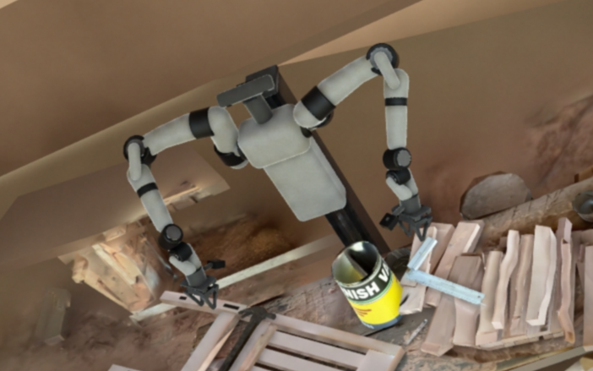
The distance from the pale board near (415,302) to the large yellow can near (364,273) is 23 cm.
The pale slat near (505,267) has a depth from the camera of 325 cm.
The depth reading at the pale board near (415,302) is 333 cm.
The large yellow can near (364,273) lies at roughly 350 cm from the camera.
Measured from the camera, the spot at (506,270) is 324 cm away.
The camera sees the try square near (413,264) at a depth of 341 cm.
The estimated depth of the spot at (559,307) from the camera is 309 cm.
